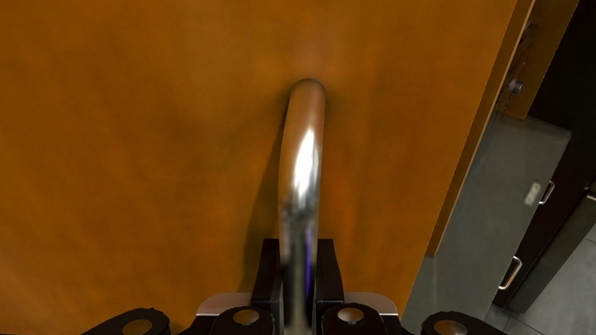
Please report how much more distance separates the camera from point (9,319) than from point (342,117). [cm] 8.8 cm.
Work out how far point (0,176) is from the camera's viewpoint. [cm] 12.8 cm.
Point (242,297) is how far from the camera (cm)? 9.9 cm.
Say the depth of point (505,140). [cm] 106.5 cm.
Where along the depth axis is point (316,282), counting from the camera (cm)? 9.9 cm.
Could you work out the distance between point (505,140) and point (9,319) (cm)? 110.7 cm.
Is the gap between the camera and point (193,142) smaller than 7.8 cm? No.
